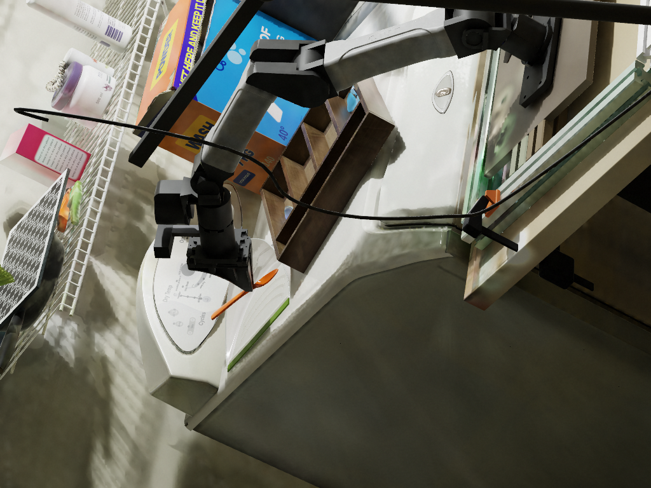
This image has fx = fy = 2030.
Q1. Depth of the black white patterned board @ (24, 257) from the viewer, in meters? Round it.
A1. Approx. 3.5 m

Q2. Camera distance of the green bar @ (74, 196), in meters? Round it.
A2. Approx. 3.6 m

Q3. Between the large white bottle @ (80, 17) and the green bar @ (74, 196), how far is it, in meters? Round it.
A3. Approx. 0.4 m

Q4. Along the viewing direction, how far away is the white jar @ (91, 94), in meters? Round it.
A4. Approx. 3.7 m

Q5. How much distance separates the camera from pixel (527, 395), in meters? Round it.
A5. Approx. 3.3 m

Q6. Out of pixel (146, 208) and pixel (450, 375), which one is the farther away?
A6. Pixel (146, 208)

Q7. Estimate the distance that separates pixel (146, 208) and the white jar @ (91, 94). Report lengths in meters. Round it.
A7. Approx. 0.4 m

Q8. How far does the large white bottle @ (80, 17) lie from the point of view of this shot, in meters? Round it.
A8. Approx. 3.8 m

